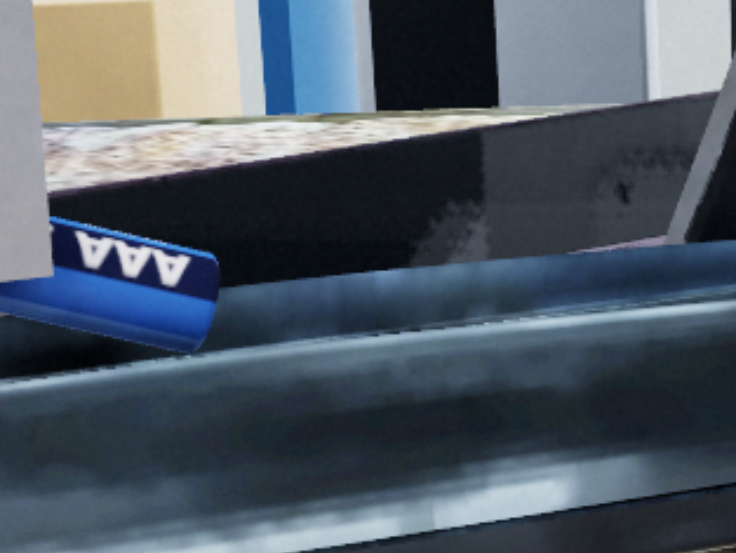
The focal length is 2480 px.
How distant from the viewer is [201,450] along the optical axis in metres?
0.231

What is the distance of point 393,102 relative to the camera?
211.5 centimetres

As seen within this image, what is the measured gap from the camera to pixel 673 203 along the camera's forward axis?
34.2 cm

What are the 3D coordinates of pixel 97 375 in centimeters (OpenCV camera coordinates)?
(-2.5, 0.9, 23.4)

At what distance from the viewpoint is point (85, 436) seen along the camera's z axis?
0.754ft

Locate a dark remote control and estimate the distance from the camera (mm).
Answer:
(666, 401), 241 mm

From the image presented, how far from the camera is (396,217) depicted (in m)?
0.343

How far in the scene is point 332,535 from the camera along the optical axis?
233 millimetres

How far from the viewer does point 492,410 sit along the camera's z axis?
0.237 meters

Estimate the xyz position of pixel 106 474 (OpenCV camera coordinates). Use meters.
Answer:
(-0.024, 0.018, 0.229)

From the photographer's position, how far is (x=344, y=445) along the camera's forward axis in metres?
0.233
